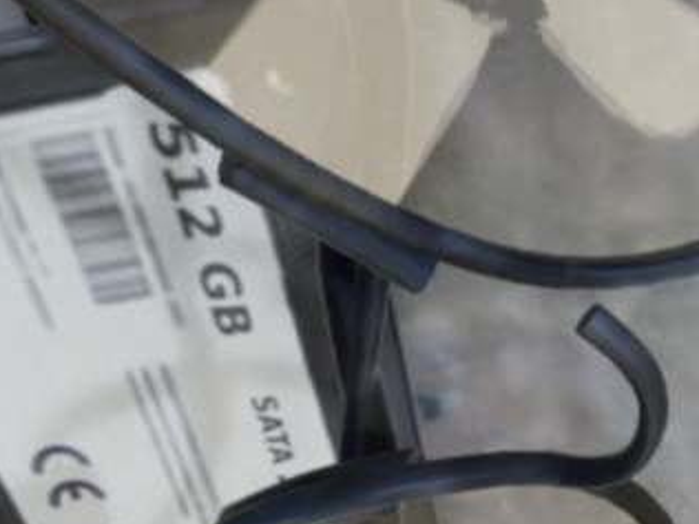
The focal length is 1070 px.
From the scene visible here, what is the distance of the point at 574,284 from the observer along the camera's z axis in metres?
0.073

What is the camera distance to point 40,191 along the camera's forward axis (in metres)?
0.132

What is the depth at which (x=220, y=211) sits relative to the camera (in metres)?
0.134

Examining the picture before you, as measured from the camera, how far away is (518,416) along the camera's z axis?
0.149 meters

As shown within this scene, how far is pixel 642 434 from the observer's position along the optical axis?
0.250 ft

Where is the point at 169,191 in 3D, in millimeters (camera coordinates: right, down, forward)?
(-22, -9, 132)

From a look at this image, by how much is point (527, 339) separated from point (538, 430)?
0.017m

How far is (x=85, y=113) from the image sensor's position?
127 millimetres

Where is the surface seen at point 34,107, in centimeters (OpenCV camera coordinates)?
(-3.6, -1.8, 12.6)

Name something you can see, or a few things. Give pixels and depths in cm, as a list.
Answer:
- dark framed eyeglasses (547,100): 6.3 cm

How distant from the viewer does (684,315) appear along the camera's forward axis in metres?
0.129

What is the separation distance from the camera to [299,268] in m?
0.139
